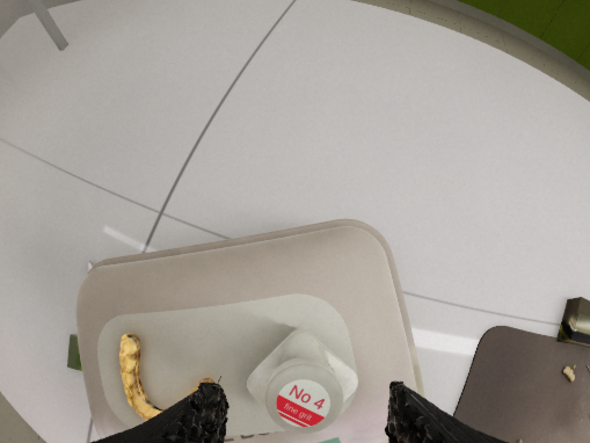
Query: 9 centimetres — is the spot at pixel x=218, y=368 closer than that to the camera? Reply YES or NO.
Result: NO
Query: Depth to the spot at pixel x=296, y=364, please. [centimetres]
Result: 10.0 centimetres
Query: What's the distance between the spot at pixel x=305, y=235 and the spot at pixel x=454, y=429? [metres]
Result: 0.174 metres
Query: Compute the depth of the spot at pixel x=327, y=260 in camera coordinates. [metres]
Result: 0.185 metres
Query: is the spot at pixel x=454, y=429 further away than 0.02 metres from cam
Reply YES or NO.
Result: YES
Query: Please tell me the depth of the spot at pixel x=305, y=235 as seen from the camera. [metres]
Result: 0.212 metres
